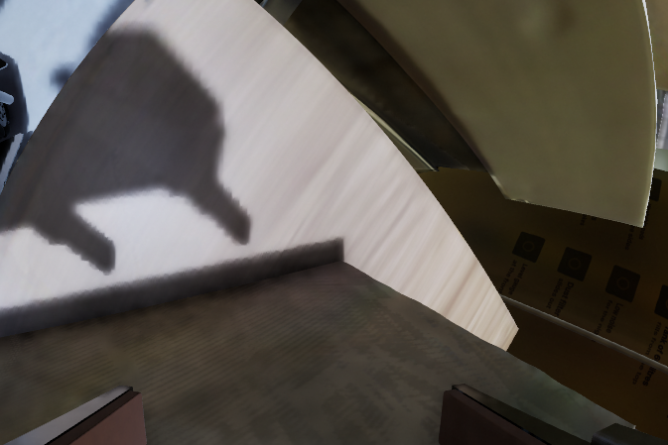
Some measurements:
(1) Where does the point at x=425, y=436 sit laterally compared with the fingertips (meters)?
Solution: 0.040 meters to the right
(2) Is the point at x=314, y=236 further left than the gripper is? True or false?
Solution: False
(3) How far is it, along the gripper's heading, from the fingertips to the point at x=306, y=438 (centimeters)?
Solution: Approx. 1.9 centimeters
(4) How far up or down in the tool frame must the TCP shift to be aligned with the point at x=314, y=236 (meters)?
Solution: 0.063 meters up
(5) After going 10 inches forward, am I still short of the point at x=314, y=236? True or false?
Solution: False
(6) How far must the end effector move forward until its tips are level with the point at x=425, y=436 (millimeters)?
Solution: Approx. 15 millimeters
